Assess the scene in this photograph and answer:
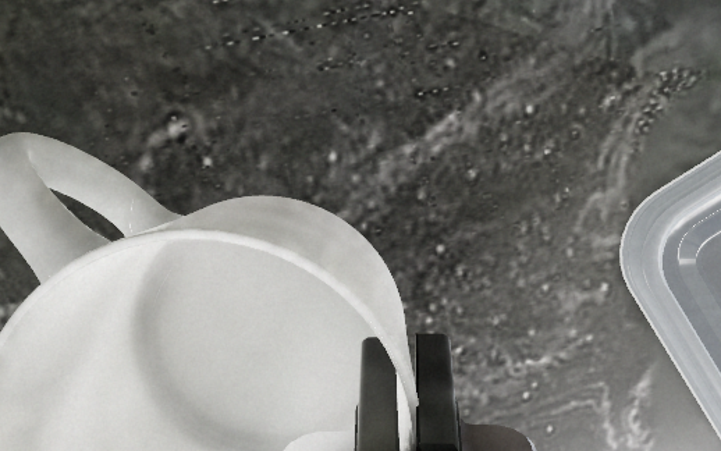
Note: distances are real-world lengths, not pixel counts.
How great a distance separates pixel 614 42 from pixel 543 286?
0.085m

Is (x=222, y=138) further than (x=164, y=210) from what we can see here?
Yes

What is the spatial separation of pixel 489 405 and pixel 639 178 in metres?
0.094

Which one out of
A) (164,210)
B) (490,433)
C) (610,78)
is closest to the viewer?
(490,433)

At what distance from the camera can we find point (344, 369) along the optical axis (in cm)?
21.5

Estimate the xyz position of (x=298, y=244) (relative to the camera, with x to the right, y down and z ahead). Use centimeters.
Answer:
(-1.1, 0.3, 13.7)

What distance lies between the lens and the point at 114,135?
257 millimetres

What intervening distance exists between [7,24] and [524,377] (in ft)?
0.691

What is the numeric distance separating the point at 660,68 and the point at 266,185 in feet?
0.452

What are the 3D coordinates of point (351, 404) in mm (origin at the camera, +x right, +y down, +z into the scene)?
(-3, 51, 216)

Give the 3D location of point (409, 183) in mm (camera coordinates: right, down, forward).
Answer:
(17, -14, 257)

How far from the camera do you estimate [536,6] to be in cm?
24.9

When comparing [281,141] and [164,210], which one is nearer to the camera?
[164,210]

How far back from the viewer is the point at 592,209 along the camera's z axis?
0.257m

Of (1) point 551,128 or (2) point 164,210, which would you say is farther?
(1) point 551,128

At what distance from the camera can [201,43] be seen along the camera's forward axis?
252mm

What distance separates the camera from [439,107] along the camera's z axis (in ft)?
0.831

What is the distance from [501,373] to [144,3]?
17.4 cm

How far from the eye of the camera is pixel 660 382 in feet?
0.865

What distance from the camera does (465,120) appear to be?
254 millimetres

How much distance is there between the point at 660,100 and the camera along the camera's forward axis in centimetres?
25.2

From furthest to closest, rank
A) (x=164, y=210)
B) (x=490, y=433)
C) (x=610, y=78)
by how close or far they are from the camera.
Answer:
(x=610, y=78)
(x=164, y=210)
(x=490, y=433)

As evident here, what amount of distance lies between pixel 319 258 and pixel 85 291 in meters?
0.055
